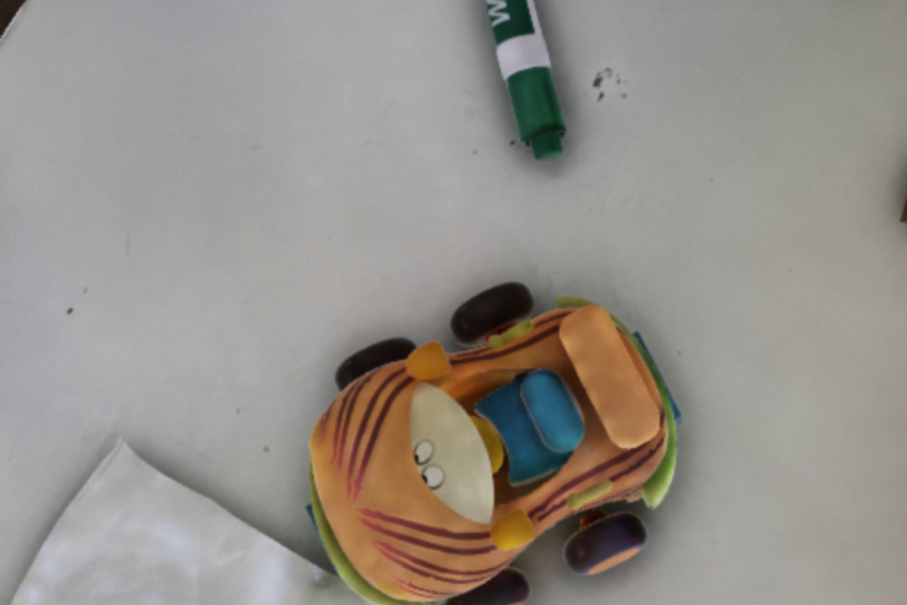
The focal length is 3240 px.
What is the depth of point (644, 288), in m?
1.094
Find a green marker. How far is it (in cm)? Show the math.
Position in the image: (530, 50)
Endpoints: (494, 40), (539, 29)
Size in the image = sqrt((539 - 494)**2 + (40 - 29)**2) = 46 px
Actual size ~ 1.6 cm
Distance from the camera = focal length * actual size / size in the image = 3240 * 1.6 / 46 = 112.7 cm
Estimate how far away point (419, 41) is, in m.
1.111
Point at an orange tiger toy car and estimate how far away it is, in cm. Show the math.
Position in the image: (584, 403)
Endpoints: (321, 538), (659, 374)
Size in the image = sqrt((659 - 321)**2 + (538 - 374)**2) = 376 px
Actual size ~ 12.3 cm
Distance from the camera = focal length * actual size / size in the image = 3240 * 12.3 / 376 = 106.0 cm
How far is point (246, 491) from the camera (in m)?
1.084
